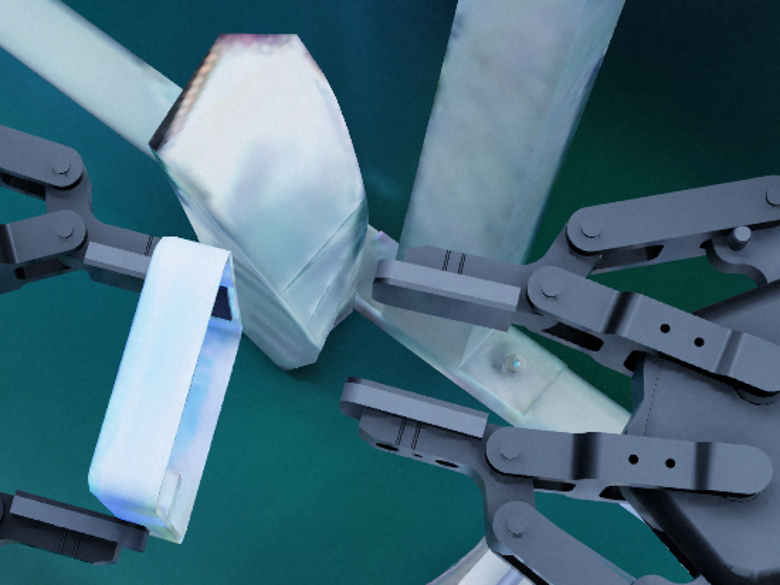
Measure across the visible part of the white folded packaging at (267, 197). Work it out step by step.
True span ≈ 8.6 cm
Opposite edges: (196, 234), (354, 154)
Span in pixels = √((354 - 196)² + (234 - 154)²) = 177 px
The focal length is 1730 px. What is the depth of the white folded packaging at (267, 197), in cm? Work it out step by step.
Distance from the camera = focal length × true span / span in pixels = 1730 × 8.6 / 177 = 84.1 cm
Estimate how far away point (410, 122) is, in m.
0.924
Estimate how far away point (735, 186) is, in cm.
44.6
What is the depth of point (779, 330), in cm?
43.9
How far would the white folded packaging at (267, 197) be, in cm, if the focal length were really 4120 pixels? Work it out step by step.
Distance from the camera = focal length × true span / span in pixels = 4120 × 8.6 / 177 = 200.2 cm
